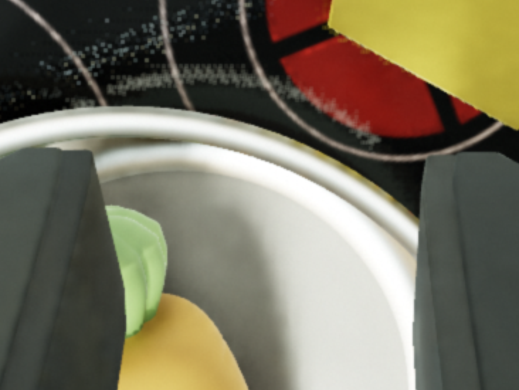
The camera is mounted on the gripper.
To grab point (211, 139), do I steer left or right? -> left
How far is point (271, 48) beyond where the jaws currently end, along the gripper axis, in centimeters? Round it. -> 8
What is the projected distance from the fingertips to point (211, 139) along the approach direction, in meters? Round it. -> 0.04
